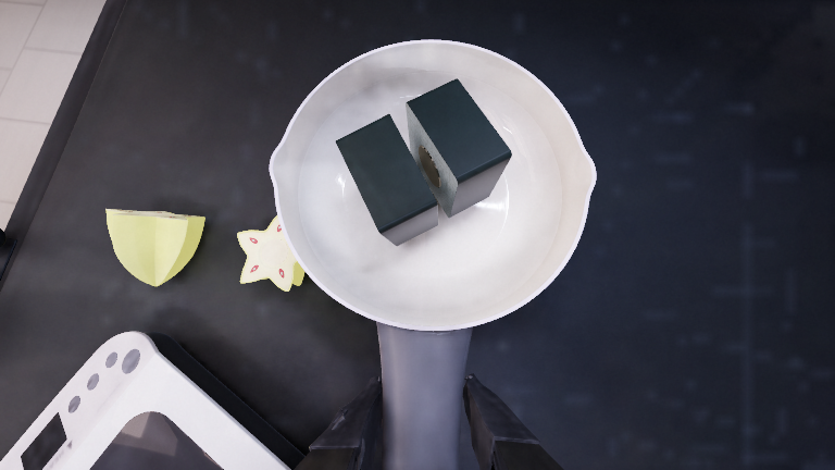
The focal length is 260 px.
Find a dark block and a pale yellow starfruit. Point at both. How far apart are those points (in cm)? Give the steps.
Dark block: pixel (457, 170), depth ≈ 8.5 cm
Pale yellow starfruit: pixel (139, 242), depth ≈ 15.8 cm
Gap in the image plane ≈ 18.1 cm
Depth gap = 15.8 - 8.5 = 7.3 cm
Total distance = sqrt(gap in the image plane^2 + depth gap^2) = sqrt(18.1^2 + 7.3^2) = 19.5 cm
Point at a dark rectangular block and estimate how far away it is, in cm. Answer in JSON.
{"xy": [366, 152], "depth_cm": 8.8}
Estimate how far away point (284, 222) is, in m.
0.095
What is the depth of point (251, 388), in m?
0.174
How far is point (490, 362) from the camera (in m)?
0.173
